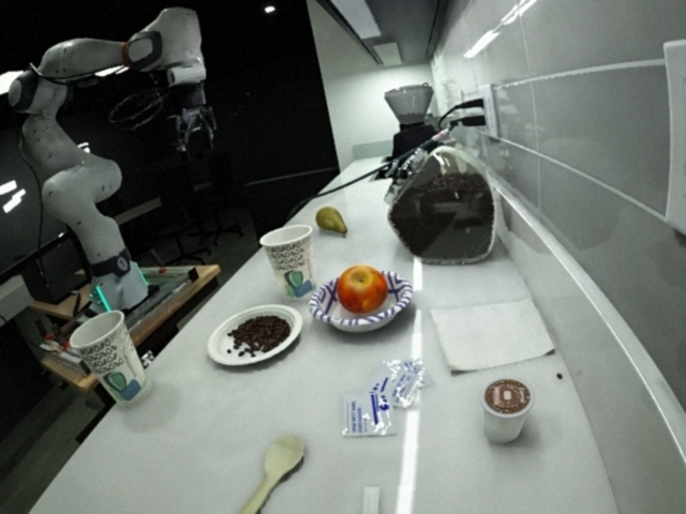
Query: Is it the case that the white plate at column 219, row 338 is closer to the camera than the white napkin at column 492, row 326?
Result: No
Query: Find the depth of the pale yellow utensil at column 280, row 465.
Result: 27.4 centimetres
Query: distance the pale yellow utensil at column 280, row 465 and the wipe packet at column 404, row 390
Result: 15.2 centimetres
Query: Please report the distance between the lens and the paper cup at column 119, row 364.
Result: 35.1 centimetres
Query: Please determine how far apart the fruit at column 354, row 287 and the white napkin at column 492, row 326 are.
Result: 19.7 centimetres
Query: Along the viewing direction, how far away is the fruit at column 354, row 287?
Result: 46.9 centimetres
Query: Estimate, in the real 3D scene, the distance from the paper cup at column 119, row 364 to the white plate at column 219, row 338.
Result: 16.6 centimetres
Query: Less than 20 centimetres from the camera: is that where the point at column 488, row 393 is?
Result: No
